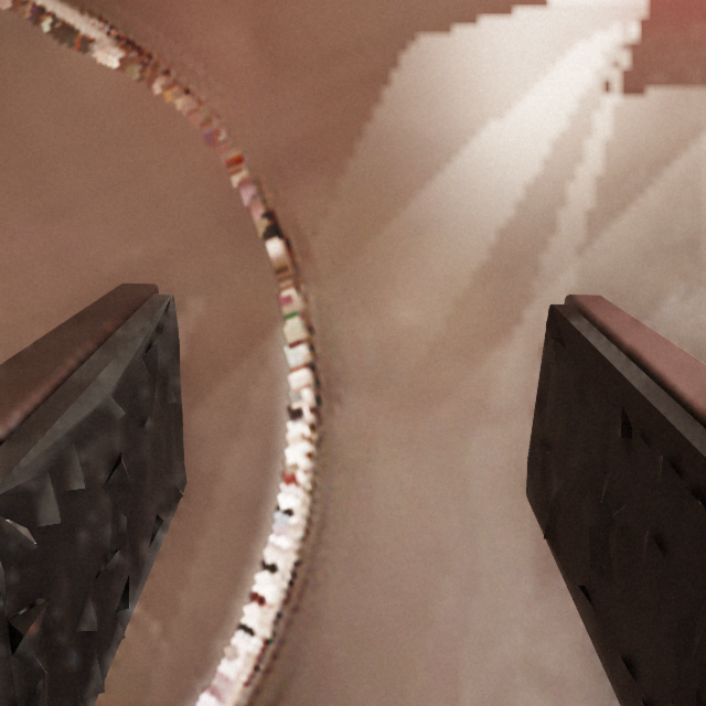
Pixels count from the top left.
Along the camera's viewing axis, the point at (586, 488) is six centimetres out.
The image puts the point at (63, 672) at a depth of five centimetres.
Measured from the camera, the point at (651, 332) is six centimetres away.
